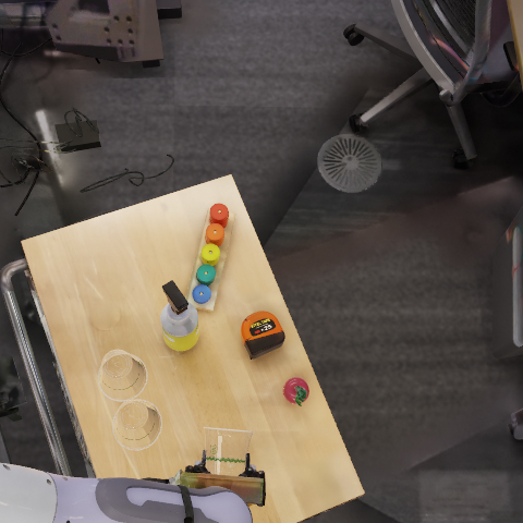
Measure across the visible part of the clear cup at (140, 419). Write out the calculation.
Physical size ≈ 9.1 cm
Edge pixels: (118, 442), (154, 406)
Size in the image = √((154 − 118)² + (442 − 406)²) = 51 px
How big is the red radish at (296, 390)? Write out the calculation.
Physical size ≈ 5.1 cm
Edge pixels: (284, 384), (308, 396)
Size in the image = √((308 − 284)² + (396 − 384)²) = 27 px
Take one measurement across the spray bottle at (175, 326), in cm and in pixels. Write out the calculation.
Physical size ≈ 6.4 cm
Edge pixels: (162, 327), (198, 325)
Size in the image = √((198 − 162)² + (327 − 325)²) = 36 px
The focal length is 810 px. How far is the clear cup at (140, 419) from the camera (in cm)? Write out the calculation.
Distance = focal length × physical size ÷ size in the image = 810 × 9.1 ÷ 51 = 144.5 cm
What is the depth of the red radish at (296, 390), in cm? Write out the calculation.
Distance = focal length × physical size ÷ size in the image = 810 × 5.1 ÷ 27 = 153.0 cm
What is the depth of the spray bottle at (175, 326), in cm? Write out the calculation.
Distance = focal length × physical size ÷ size in the image = 810 × 6.4 ÷ 36 = 144.0 cm
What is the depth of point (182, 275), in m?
1.629
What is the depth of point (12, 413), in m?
1.665
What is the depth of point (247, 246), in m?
1.665
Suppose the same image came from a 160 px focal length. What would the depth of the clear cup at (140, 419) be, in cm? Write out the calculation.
Distance = focal length × physical size ÷ size in the image = 160 × 9.1 ÷ 51 = 28.5 cm
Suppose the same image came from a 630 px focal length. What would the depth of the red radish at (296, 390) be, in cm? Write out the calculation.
Distance = focal length × physical size ÷ size in the image = 630 × 5.1 ÷ 27 = 119.0 cm
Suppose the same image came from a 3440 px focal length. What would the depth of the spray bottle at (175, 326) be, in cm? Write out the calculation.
Distance = focal length × physical size ÷ size in the image = 3440 × 6.4 ÷ 36 = 611.6 cm
